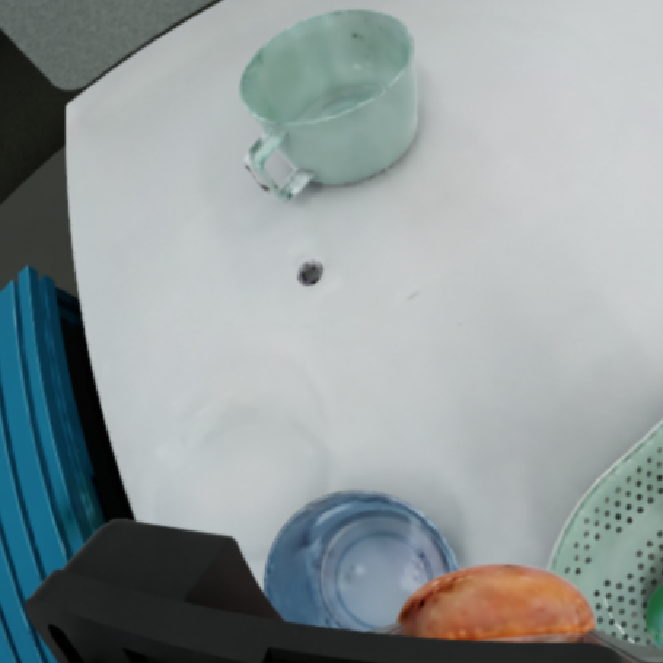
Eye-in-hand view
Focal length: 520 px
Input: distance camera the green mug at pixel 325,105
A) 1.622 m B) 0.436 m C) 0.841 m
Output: B
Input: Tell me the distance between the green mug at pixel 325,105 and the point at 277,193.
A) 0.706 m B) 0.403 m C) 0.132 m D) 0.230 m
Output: C
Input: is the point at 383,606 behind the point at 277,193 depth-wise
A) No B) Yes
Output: A
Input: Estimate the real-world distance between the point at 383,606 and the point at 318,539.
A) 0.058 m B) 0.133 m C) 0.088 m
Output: A
